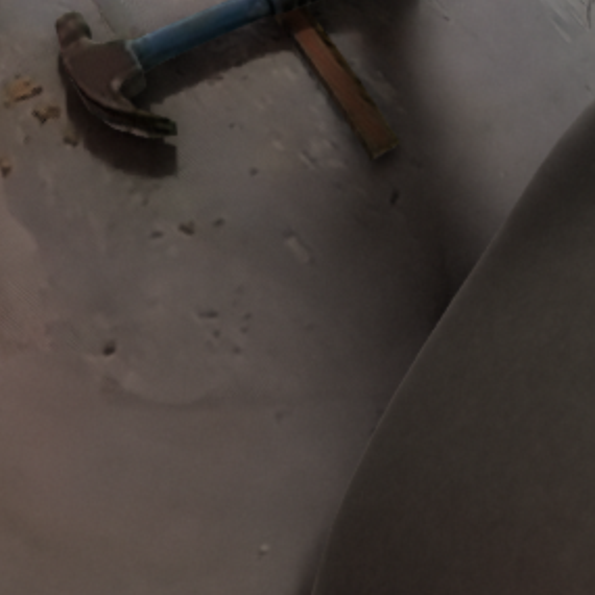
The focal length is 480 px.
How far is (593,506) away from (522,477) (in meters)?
0.024

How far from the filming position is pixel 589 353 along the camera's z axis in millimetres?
114

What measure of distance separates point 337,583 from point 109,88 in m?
0.267

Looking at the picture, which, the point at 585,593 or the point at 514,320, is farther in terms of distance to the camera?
the point at 514,320

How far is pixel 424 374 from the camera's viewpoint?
19.5cm

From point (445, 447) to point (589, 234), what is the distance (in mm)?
84

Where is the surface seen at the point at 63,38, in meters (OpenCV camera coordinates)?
(-0.135, -0.154, 0.231)

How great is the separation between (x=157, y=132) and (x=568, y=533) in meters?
0.261

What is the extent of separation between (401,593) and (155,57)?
0.934 ft

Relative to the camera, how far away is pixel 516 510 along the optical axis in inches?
4.18

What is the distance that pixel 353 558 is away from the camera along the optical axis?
16.2cm

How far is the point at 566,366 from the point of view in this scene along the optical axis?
0.120 meters

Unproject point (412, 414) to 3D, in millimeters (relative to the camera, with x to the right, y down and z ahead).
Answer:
(46, 46, 182)

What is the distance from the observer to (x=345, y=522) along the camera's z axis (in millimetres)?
186

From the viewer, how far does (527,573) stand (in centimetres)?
9.3

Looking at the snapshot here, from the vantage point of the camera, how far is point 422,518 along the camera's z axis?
13.7 cm

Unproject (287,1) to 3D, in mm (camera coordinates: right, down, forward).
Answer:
(1, -187, 266)

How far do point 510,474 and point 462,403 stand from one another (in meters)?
0.040

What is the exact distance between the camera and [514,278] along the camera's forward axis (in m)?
0.173
